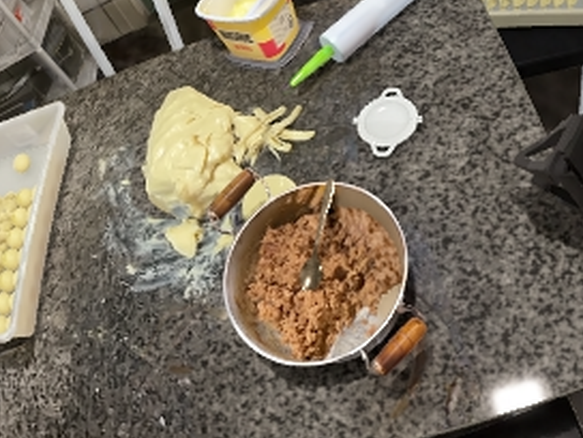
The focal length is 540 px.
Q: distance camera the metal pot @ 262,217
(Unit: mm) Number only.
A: 576
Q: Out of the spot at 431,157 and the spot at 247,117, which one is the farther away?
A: spot at 247,117
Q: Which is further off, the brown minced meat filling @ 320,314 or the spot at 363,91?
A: spot at 363,91
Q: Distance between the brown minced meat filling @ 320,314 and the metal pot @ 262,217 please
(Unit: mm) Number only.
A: 119
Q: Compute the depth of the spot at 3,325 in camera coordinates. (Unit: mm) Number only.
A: 729
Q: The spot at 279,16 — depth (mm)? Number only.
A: 730
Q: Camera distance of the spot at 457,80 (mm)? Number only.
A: 651
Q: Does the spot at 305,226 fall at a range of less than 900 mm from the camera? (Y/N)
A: Y
